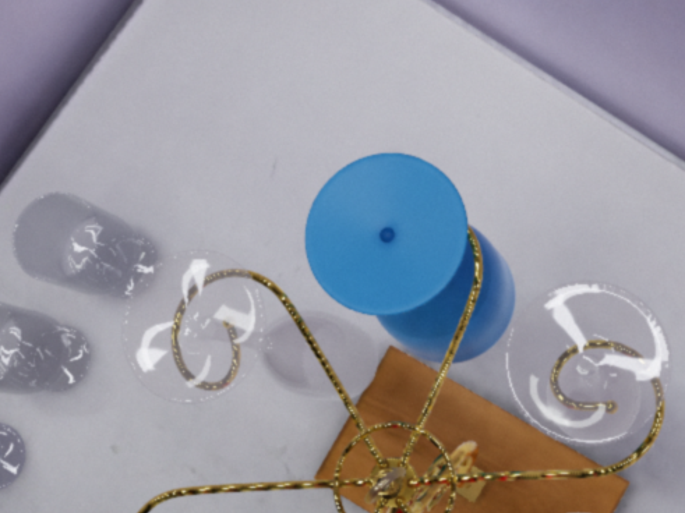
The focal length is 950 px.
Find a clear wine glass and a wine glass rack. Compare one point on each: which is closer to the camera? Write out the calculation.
Clear wine glass: pixel (588, 386), depth ≈ 40.5 cm
Wine glass rack: pixel (462, 450), depth ≈ 58.3 cm
Compare the depths: 40.5 < 58.3
Closer: clear wine glass
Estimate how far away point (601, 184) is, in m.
0.769
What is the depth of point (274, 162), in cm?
80.9
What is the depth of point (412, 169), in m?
0.432
